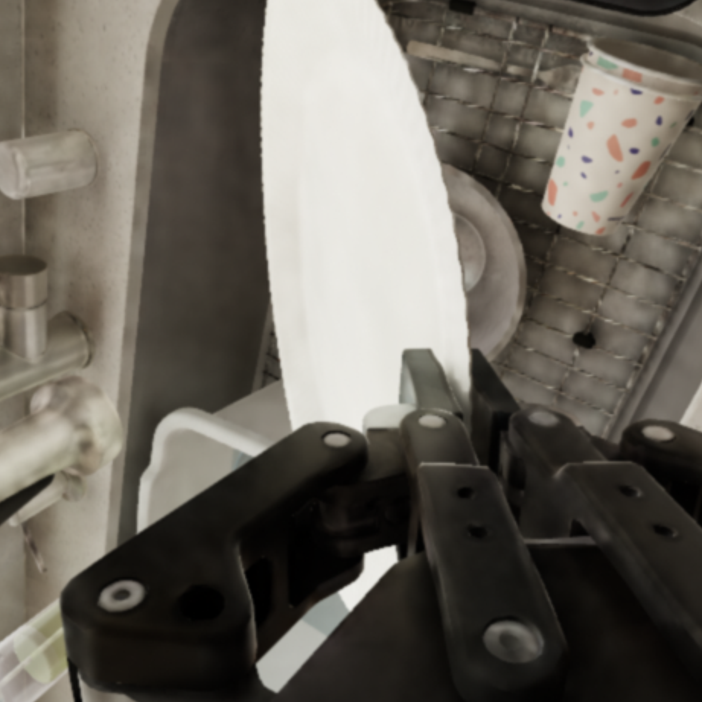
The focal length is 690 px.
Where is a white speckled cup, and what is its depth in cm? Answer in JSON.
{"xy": [585, 197], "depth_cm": 50.2}
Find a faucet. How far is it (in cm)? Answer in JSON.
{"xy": [32, 351], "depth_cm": 56.1}
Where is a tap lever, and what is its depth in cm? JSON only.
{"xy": [22, 291], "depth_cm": 53.2}
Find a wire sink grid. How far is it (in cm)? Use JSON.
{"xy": [580, 341], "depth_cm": 60.4}
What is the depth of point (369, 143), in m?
0.204
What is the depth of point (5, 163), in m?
0.491
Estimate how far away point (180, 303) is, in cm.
64.5
